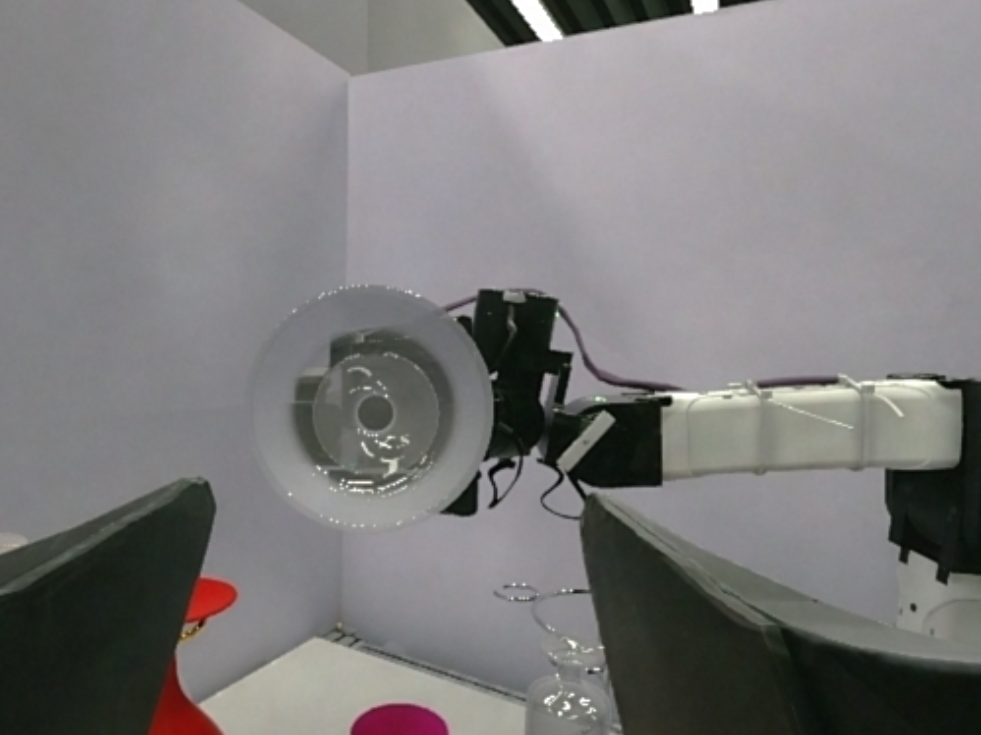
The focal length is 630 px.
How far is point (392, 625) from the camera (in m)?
1.078
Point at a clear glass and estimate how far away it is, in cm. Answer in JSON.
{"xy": [354, 417], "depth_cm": 24.6}
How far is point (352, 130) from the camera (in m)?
1.012
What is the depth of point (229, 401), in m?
0.856
